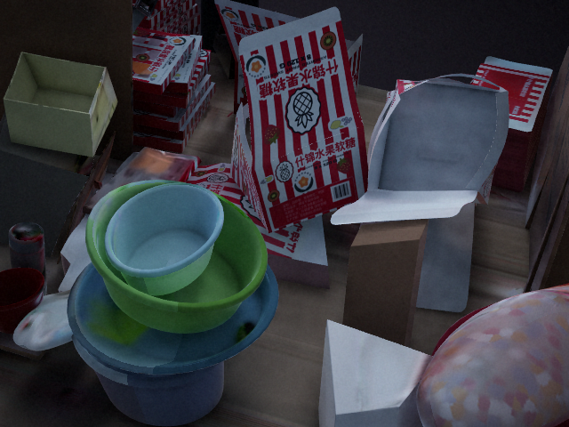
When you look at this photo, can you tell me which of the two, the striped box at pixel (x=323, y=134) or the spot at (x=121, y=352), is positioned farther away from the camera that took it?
the striped box at pixel (x=323, y=134)
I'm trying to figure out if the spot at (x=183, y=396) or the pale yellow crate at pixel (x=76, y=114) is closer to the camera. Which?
the spot at (x=183, y=396)
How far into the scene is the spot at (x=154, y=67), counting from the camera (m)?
around 2.32 m
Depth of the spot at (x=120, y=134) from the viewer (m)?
around 2.32 m
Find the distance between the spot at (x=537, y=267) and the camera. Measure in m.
around 2.05 m
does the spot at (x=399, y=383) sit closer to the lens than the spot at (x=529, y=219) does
yes
